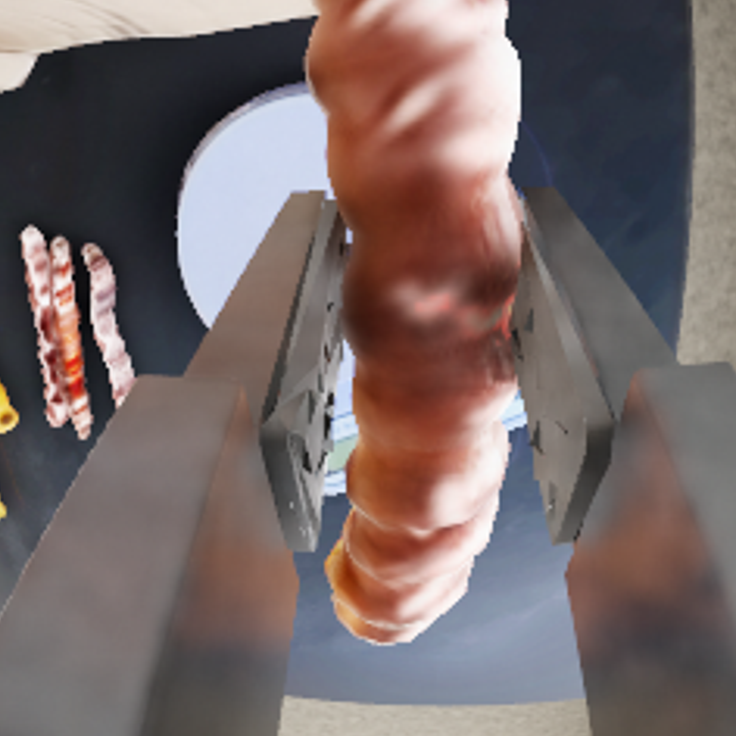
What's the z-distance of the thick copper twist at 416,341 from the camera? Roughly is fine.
6 cm

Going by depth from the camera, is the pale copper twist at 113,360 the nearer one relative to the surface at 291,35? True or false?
False

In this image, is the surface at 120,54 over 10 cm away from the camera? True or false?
True

